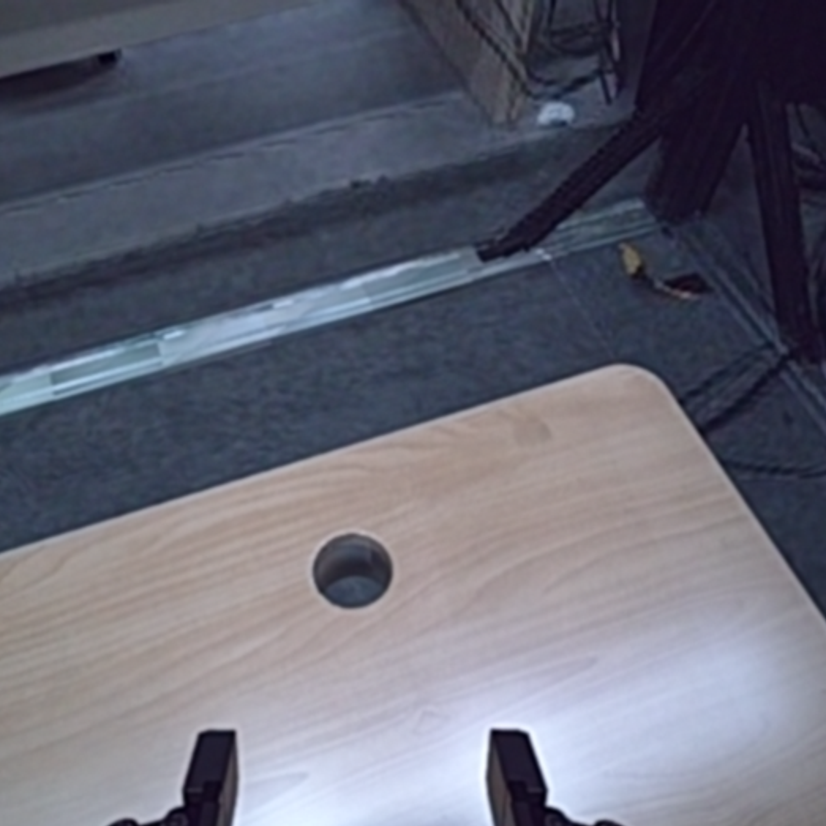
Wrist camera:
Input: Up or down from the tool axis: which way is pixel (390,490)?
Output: down
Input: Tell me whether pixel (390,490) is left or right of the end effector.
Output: right
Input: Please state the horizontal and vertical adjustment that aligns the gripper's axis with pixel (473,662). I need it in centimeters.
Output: right by 6.8 cm; down by 15.0 cm
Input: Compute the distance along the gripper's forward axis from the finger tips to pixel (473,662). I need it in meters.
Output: 0.239 m
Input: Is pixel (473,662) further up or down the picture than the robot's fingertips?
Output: up
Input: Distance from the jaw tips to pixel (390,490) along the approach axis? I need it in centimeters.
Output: 32.9 cm
